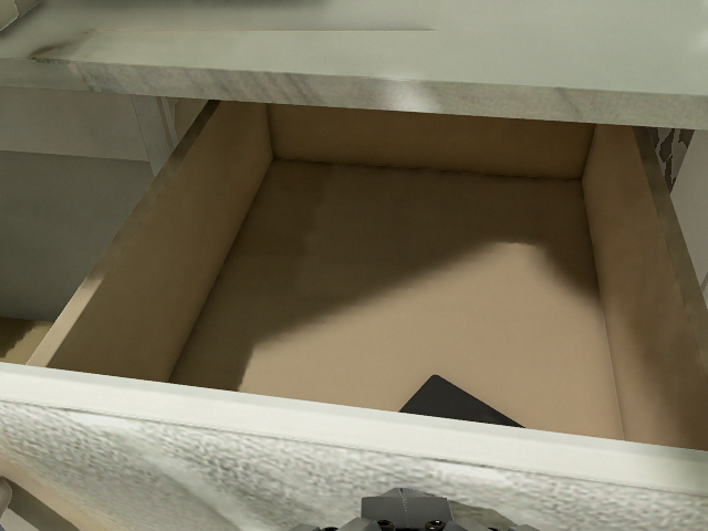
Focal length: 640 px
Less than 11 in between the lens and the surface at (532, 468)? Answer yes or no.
yes
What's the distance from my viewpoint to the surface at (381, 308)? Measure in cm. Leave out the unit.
44.1
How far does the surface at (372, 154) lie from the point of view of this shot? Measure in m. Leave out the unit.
0.563
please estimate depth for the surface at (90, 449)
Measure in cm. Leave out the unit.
23.9
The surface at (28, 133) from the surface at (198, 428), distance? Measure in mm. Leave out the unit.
806
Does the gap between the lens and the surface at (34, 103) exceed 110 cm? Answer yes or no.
no
